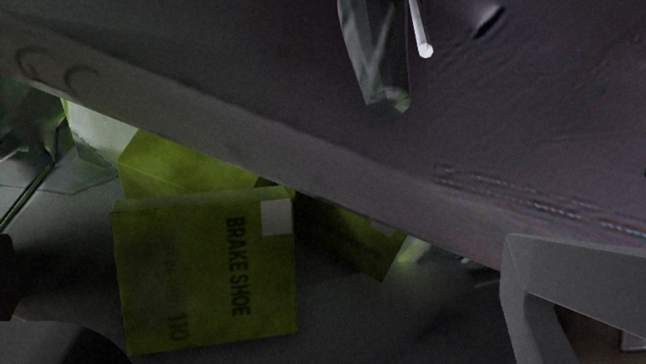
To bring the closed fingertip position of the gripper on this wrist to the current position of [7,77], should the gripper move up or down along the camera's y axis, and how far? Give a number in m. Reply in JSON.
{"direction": "up", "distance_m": 0.107}

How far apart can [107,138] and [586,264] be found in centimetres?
53.6

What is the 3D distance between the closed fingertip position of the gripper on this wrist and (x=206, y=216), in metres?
0.37

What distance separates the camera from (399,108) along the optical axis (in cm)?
19.6

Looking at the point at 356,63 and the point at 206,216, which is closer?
the point at 356,63

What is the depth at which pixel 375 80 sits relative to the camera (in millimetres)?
190

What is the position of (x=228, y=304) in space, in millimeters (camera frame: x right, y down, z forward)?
(-77, 100, 510)

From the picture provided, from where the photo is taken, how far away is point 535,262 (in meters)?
0.11

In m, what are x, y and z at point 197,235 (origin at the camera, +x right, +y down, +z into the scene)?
(-0.098, 0.042, 0.489)

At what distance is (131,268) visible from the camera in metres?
0.48

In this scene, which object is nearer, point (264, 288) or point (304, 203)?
point (264, 288)

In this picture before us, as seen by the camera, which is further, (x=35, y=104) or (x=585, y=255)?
(x=35, y=104)

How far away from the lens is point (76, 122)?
565 mm

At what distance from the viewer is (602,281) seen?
0.09m

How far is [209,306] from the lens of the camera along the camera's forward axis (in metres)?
0.51

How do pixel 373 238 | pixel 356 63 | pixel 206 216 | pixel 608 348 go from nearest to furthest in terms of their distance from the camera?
pixel 356 63
pixel 206 216
pixel 373 238
pixel 608 348

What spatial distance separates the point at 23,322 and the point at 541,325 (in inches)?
3.60

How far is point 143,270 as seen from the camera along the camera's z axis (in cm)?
48.6

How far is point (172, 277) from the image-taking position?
19.41 inches

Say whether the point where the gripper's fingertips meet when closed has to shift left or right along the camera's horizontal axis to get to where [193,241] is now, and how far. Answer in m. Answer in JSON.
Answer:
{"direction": "left", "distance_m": 0.088}

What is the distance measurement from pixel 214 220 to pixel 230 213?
0.01m

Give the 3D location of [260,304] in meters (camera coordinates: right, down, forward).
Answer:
(-0.052, 0.101, 0.517)

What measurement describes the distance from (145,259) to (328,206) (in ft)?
0.51

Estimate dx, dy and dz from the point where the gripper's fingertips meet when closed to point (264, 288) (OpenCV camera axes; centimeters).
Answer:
(-3.5, 7.1, 38.6)

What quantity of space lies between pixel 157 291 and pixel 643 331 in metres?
0.46

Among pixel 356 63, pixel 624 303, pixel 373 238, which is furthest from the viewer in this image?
pixel 373 238
